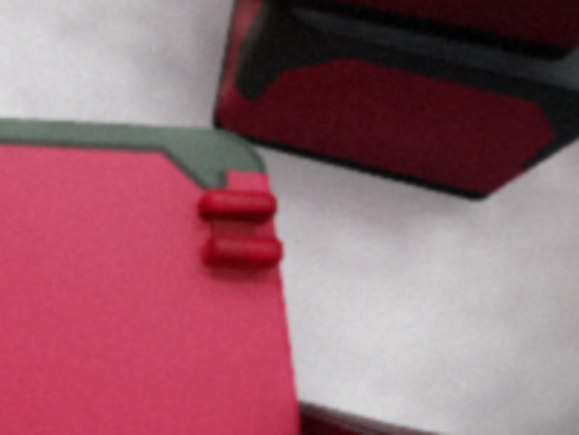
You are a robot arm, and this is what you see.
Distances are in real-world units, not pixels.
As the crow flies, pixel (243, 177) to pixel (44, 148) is 3.5 cm.
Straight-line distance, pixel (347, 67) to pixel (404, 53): 1.0 cm.
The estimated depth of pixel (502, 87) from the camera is 14.3 cm.
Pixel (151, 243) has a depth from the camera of 9.6 cm.
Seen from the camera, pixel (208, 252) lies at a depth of 9.5 cm.
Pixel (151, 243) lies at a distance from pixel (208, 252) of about 0.9 cm.
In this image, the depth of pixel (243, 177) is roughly 10.7 cm.
